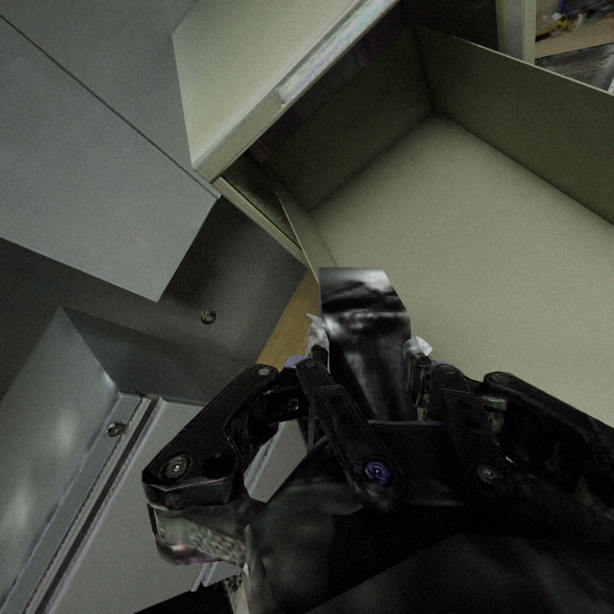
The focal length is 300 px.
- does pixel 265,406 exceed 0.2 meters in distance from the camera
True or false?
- false
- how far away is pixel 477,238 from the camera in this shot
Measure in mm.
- 435 millimeters
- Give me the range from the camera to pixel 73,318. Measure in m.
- 0.656 meters
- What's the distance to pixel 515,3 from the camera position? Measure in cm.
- 31.1 centimeters
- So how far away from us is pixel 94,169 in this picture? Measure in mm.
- 714 millimeters
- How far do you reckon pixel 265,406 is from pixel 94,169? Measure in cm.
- 86.0 centimeters
